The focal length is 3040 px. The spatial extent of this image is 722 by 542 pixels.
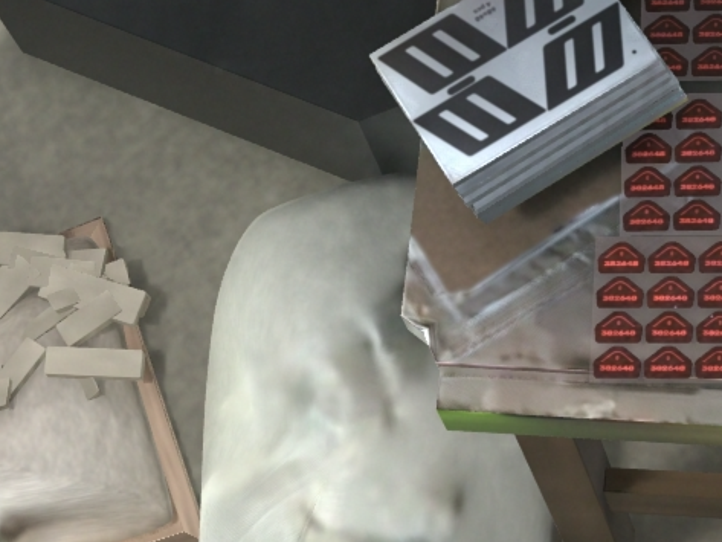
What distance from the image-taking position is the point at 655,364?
7.774 feet

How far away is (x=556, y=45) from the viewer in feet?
7.783

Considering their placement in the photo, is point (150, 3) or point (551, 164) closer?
point (551, 164)

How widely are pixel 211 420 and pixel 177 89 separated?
39.2 cm

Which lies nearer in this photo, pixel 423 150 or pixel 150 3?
pixel 423 150

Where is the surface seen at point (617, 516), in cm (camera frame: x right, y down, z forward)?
(25.6, 24.5, 303.1)

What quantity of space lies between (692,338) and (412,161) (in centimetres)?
92.3

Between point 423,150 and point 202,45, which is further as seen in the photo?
point 202,45

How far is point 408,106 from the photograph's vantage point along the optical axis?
93.59 inches

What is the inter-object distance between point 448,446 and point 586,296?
0.673 meters

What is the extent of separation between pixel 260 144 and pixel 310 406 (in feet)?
1.339

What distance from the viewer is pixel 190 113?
3.390 metres

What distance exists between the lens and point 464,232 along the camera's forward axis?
244.4cm

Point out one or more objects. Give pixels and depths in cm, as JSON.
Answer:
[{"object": "red sticker sheet", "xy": [663, 281], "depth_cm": 239.3}]

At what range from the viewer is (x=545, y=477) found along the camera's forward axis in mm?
2846

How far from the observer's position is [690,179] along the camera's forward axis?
2421 millimetres

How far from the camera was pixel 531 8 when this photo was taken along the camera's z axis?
2.388 meters

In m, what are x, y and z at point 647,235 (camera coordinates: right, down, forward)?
(0.228, -0.028, 2.413)
